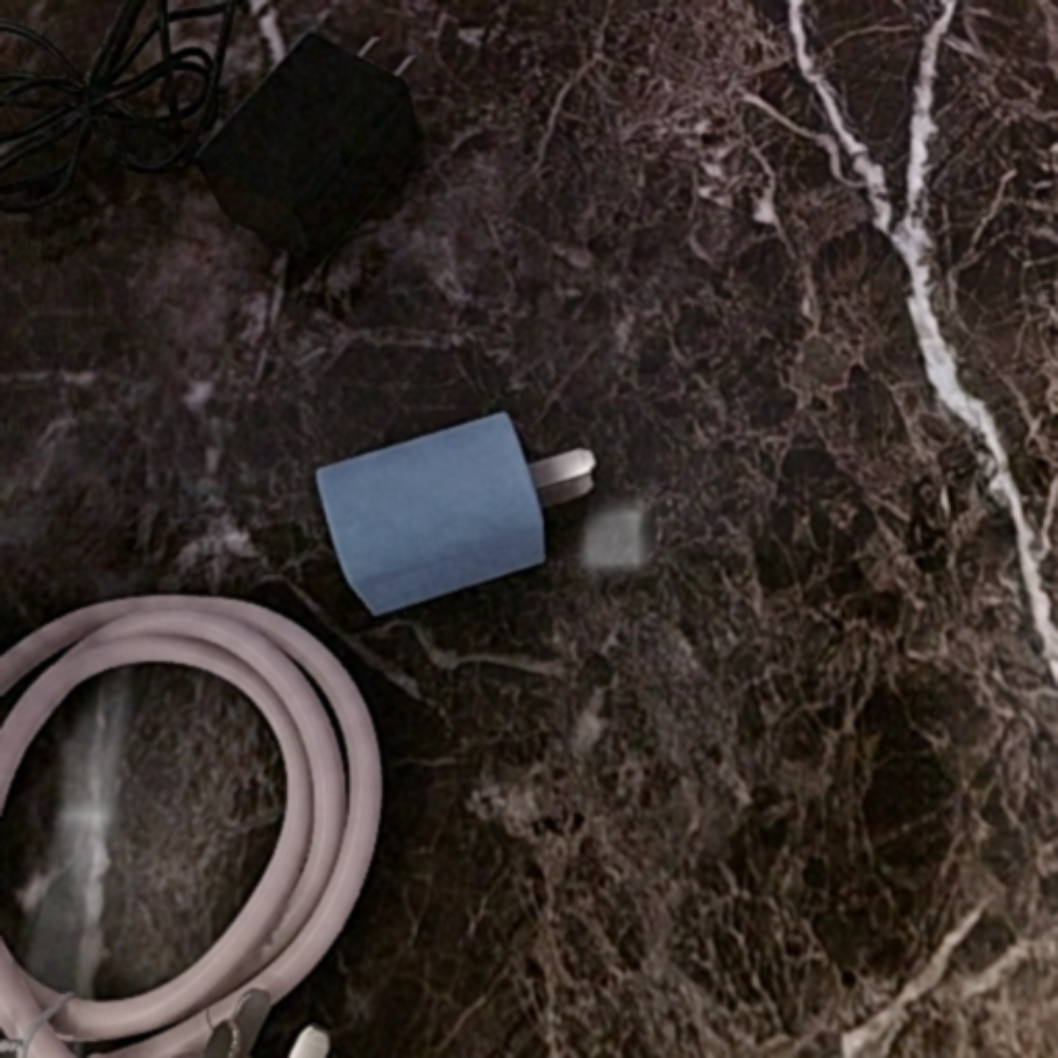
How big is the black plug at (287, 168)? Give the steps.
True size ≈ 5.6 cm
Opposite edges: (240, 225), (374, 64)
Apparent size = sqrt((374 - 240)^2 + (225 - 64)^2) = 209 px
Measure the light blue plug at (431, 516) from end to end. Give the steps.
True size ≈ 5.9 cm
Opposite edges: (334, 546), (595, 466)
Apparent size = sqrt((595 - 334)^2 + (546 - 466)^2) = 273 px
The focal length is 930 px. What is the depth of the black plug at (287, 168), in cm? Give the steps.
Distance = focal length * true size / apparent size = 930 * 5.6 / 209 = 24.9 cm
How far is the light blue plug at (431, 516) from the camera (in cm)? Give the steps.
Distance = focal length * true size / apparent size = 930 * 5.9 / 273 = 20.1 cm
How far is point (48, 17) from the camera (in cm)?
29.0
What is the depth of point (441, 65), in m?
0.280
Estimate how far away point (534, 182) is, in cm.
26.5
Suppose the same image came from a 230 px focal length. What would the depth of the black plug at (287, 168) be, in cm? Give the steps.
Distance = focal length * true size / apparent size = 230 * 5.6 / 209 = 6.2 cm
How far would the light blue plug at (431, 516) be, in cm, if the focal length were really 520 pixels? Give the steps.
Distance = focal length * true size / apparent size = 520 * 5.9 / 273 = 11.2 cm
